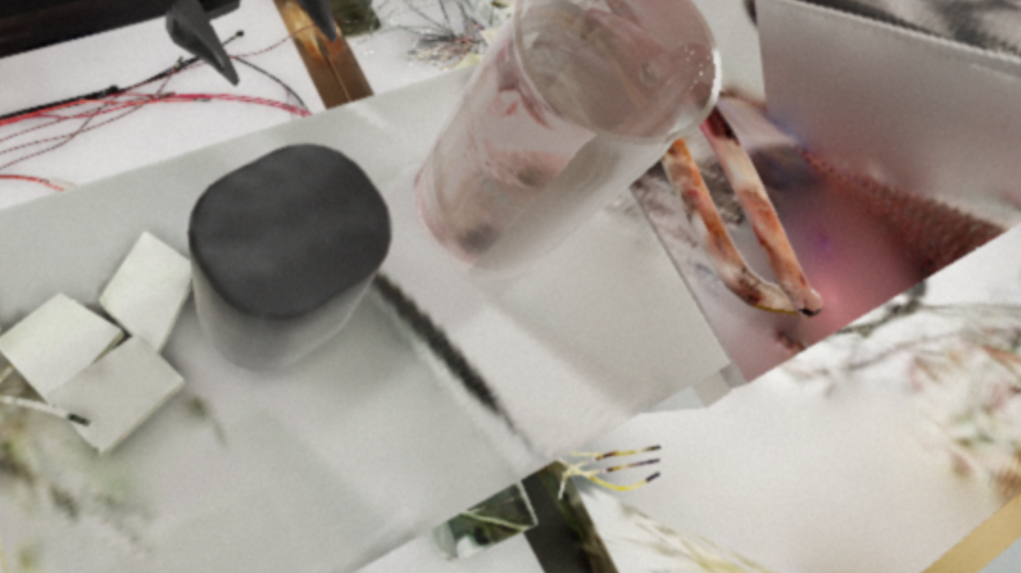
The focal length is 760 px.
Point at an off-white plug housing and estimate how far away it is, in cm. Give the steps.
Pixel: (127, 387)
Edges: (93, 363), (143, 420)
Size in pixels = sqrt((143 - 93)^2 + (420 - 363)^2) = 76 px
True size ≈ 3.5 cm
Distance from the camera = focal length * true size / size in pixels = 760 * 3.5 / 76 = 35.0 cm
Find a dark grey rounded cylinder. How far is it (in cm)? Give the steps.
Pixel: (295, 215)
Edges: (196, 301), (385, 201)
Size in pixels = sqrt((385 - 196)^2 + (301 - 201)^2) = 214 px
True size ≈ 9.1 cm
Distance from the camera = focal length * true size / size in pixels = 760 * 9.1 / 214 = 32.3 cm
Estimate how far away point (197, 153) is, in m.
0.415
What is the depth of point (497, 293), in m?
0.431
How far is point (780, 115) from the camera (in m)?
0.530
